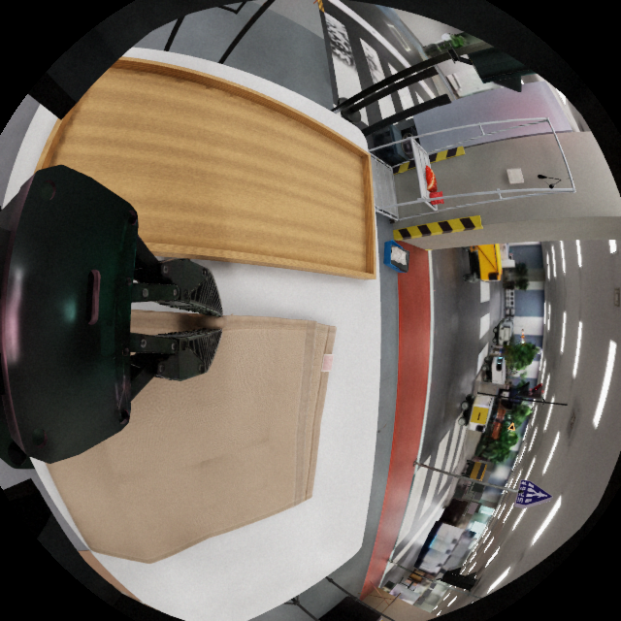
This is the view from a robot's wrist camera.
### Please report the distance between the lens and the surface at [370, 427]. Give it in millimetres.
471

### Give me the depth of the surface at [148, 460]. Give it in millimetres.
173

### Estimate depth: the surface at [334, 148]. Give it in millimetres.
373

### The rack near [383, 194] — depth, in millimetres?
1805

### Between the surface at [445, 197] and the wooden tray wall near [166, 248], which is nearer the lens?
wooden tray wall near [166, 248]

